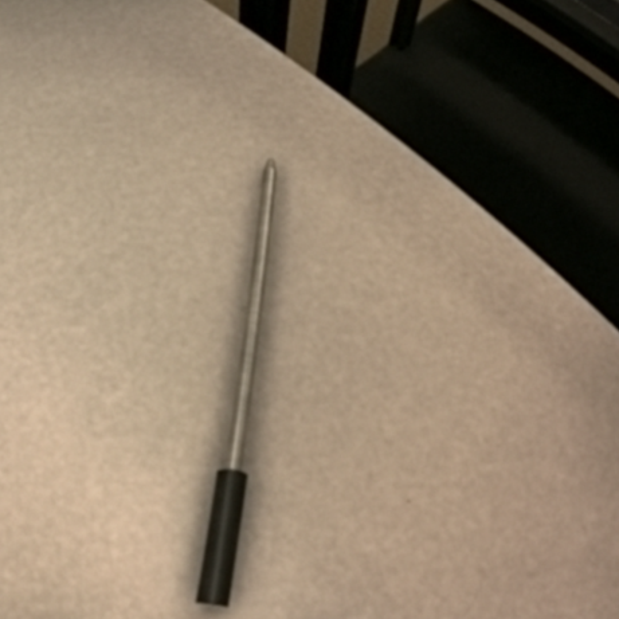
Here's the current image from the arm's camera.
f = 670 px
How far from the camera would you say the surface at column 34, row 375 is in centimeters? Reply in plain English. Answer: Estimated at 23.5 centimetres.
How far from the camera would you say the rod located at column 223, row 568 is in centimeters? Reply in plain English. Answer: Estimated at 20.4 centimetres.
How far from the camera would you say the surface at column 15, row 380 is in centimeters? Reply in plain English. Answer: Estimated at 23.3 centimetres.
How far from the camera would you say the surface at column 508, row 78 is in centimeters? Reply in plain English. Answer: Estimated at 109.1 centimetres.
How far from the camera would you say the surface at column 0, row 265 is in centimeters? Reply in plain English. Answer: Estimated at 25.3 centimetres.
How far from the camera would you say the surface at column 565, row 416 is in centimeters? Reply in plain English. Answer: Estimated at 25.5 centimetres.
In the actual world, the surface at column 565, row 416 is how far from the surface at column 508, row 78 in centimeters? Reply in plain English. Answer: It comes to 97.5 centimetres.
